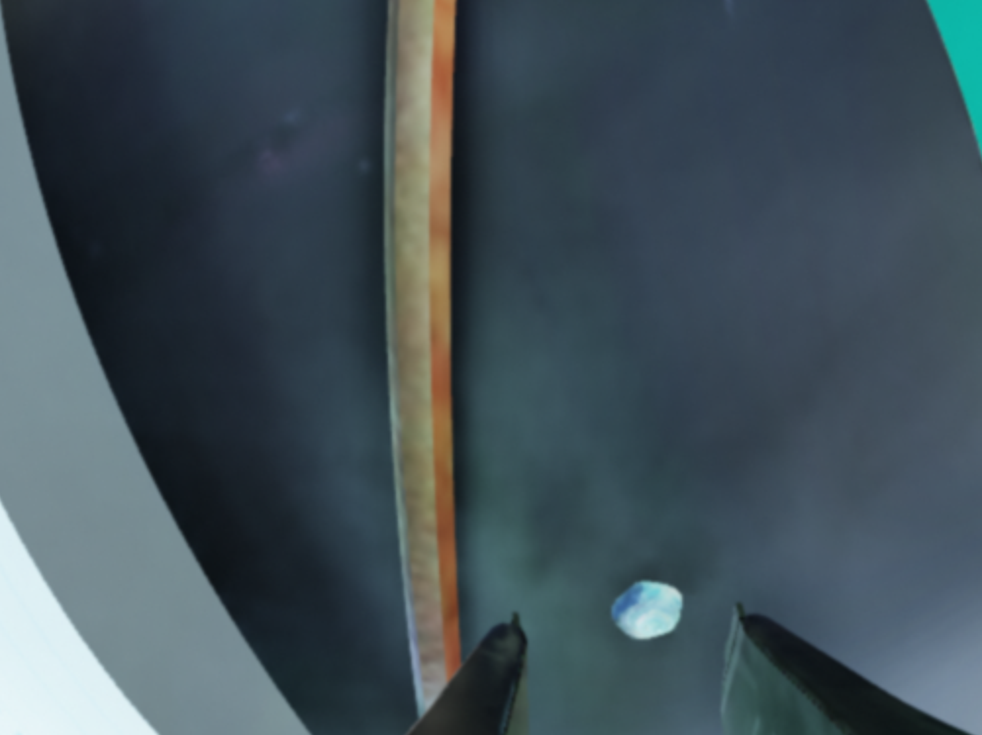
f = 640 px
how far do the fingers have to go forward to get to the pencil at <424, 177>
0.7 centimeters
Closer to the TCP: the bead or the spot at <112, 308>?
The bead
Please tell me if, in the camera image, the end effector must shift up or down to be aimed at the pencil.
Up
Along the gripper's forward direction, how far do the fingertips have left to the spot at <496, 247>?
1.3 centimeters
Is the tool tip left of the pencil? Write 1 for yes and 0 for no.
0
Please report the left/right offset of the spot at <496, 247> from the gripper.
Left 1.7 centimeters
